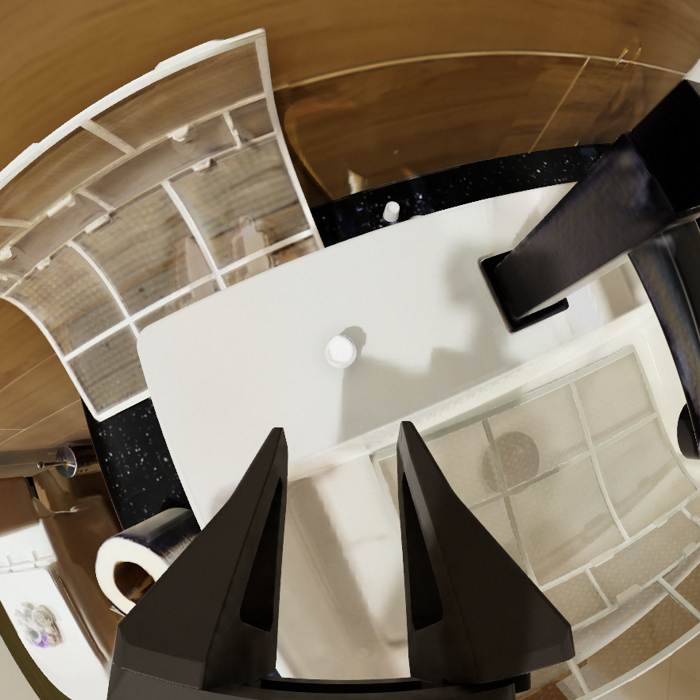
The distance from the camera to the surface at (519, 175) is 35.8 centimeters.
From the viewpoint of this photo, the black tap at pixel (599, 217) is 9.7 centimeters away.
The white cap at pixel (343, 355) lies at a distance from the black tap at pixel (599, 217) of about 11.7 centimeters.
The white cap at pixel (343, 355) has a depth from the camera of 16.2 centimeters.
